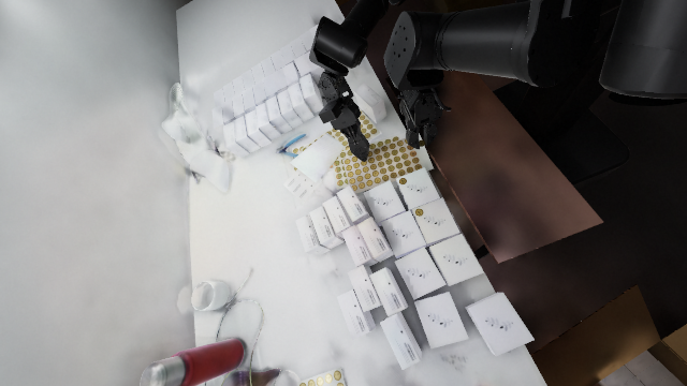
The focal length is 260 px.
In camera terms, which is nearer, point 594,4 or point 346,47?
point 594,4

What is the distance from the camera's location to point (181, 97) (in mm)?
1256

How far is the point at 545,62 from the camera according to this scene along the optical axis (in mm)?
256

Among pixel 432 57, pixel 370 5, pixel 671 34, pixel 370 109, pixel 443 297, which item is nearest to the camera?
pixel 671 34

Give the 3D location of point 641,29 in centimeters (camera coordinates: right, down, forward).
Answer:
(23.3, -12.8, 20.1)

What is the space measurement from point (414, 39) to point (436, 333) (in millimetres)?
602

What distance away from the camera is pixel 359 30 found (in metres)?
0.64

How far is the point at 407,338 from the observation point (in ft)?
1.89

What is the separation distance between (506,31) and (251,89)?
947 millimetres

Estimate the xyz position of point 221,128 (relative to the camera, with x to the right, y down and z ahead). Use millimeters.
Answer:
(-479, -255, 1010)

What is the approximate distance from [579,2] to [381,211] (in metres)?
0.56

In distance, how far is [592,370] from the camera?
93.0cm

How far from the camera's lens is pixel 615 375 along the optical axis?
998 millimetres

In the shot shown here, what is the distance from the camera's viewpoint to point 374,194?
2.484 ft

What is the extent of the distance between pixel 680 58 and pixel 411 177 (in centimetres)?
55.5

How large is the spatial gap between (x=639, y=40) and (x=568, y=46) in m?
0.06

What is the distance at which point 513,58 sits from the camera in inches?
10.40

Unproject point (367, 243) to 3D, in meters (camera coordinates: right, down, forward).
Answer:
(0.063, 0.133, 0.673)

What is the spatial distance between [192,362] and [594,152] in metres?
1.58

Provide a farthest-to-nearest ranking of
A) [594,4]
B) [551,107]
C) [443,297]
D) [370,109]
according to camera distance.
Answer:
[551,107] → [370,109] → [443,297] → [594,4]

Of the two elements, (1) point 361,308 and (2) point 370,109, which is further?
(2) point 370,109

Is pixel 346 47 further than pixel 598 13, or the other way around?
pixel 346 47

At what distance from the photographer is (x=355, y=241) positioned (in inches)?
26.92
